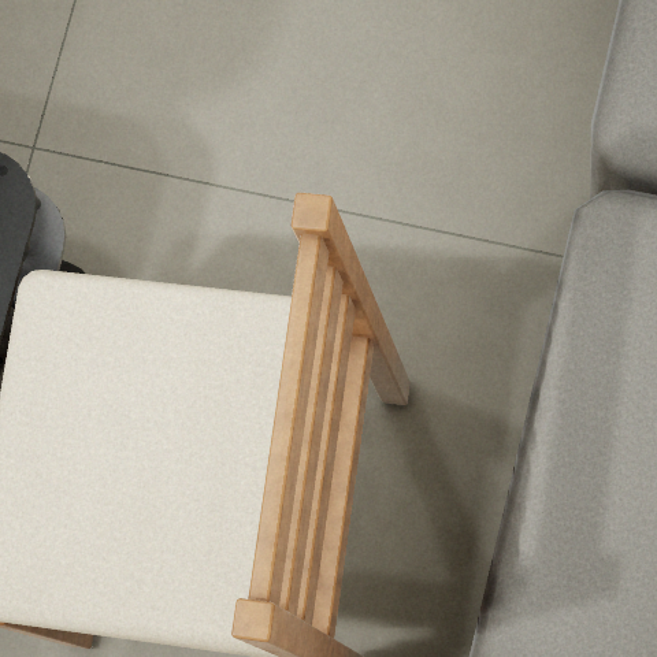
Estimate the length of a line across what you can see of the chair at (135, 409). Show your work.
Real size ≈ 41.7 cm
Edge pixels: (1, 386), (359, 448)
Size in pixels = √((359 − 1)² + (448 − 386)²) = 363 px
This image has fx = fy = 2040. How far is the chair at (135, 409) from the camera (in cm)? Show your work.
Distance from the camera = focal length × real size ÷ size in pixels = 2040 × 41.7 ÷ 363 = 234.3 cm
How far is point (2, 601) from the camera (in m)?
2.291
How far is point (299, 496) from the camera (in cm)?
197.5
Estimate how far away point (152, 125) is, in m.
2.897
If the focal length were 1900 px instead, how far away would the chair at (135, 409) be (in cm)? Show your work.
Distance from the camera = focal length × real size ÷ size in pixels = 1900 × 41.7 ÷ 363 = 218.3 cm
